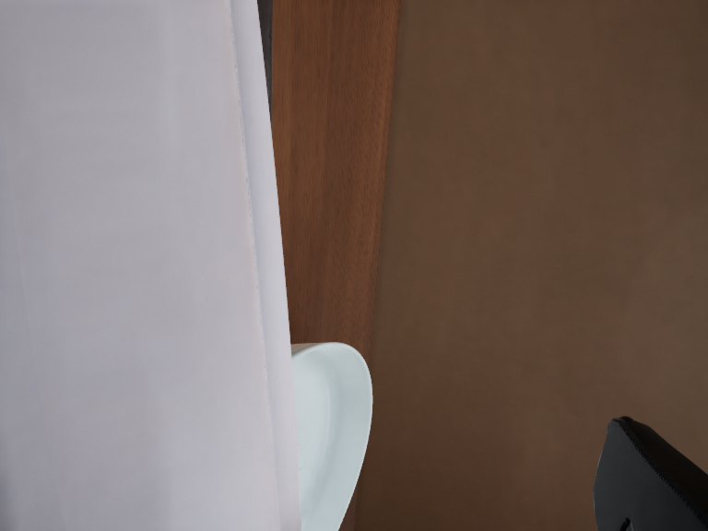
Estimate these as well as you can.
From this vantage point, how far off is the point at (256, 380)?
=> Around 6.9 cm.
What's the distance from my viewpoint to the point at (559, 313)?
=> Around 50.0 cm.
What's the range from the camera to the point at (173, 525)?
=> Around 6.4 cm.
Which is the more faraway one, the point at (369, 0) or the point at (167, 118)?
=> The point at (369, 0).
